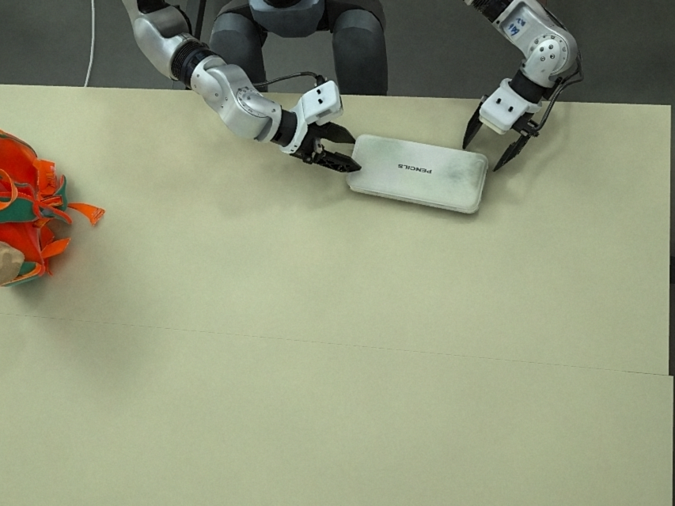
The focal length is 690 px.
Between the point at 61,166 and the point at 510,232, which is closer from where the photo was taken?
the point at 510,232

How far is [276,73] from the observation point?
1966mm

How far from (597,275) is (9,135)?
0.910 metres

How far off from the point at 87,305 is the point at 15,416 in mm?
200

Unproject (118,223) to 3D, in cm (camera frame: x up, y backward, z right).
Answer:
(4.8, -111.9, -35.4)

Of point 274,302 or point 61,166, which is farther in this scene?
point 61,166

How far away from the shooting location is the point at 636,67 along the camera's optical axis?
5.920 feet

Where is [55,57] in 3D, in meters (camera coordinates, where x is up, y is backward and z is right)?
(0.592, -2.095, -0.851)

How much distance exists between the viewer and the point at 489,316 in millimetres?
993

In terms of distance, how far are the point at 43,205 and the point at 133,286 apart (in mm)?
180

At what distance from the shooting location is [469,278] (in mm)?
1010

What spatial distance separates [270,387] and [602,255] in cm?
51.7

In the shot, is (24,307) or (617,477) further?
(24,307)

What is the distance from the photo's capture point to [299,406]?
3.304 feet

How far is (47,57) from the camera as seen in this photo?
210.0cm

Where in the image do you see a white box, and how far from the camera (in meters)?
(441, 189), 1.014 meters

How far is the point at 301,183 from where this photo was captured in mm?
1085

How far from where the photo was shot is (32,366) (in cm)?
108.7
